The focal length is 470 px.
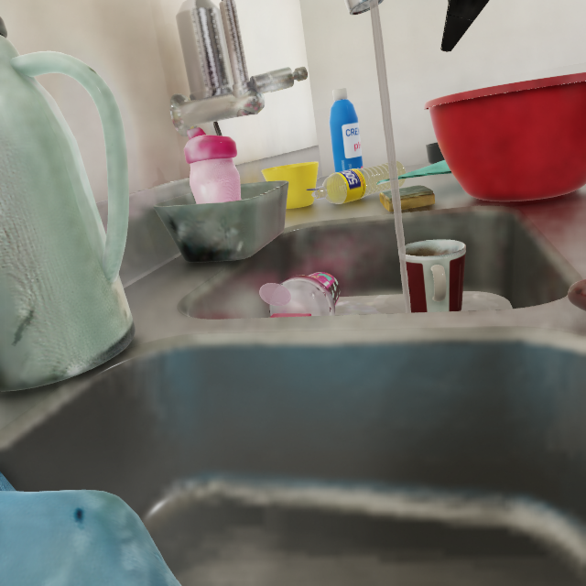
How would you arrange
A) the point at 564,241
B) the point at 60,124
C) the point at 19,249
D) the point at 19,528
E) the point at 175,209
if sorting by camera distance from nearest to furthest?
the point at 19,528 < the point at 19,249 < the point at 60,124 < the point at 564,241 < the point at 175,209

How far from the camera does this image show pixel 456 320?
12.26 inches

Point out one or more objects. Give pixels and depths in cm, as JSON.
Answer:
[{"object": "grey-green bin", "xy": [258, 211], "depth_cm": 56.5}, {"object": "red plastic bowl", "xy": [549, 128], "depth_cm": 55.0}, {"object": "blue bottle", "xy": [350, 147], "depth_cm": 98.0}, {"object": "chrome tap", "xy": [200, 34], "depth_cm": 62.3}]

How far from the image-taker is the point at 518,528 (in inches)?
12.11

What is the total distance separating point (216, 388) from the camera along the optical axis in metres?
0.363

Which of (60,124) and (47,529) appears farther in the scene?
(60,124)

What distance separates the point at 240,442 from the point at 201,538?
0.072m

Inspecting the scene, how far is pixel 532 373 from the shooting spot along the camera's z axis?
28.7 centimetres

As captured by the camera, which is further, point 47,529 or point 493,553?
point 493,553

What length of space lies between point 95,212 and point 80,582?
227 millimetres

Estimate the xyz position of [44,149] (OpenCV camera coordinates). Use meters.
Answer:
(-0.151, -0.087, 0.283)

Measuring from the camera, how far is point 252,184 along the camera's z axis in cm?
70.7

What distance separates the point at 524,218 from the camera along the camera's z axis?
1.842 ft

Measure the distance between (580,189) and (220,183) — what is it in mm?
508

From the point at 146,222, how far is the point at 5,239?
12.19 inches

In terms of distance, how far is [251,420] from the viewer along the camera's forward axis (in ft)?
1.190

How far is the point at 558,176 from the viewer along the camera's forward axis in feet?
1.933

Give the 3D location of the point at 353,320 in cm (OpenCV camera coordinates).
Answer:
(4.4, 2.0, 33.8)
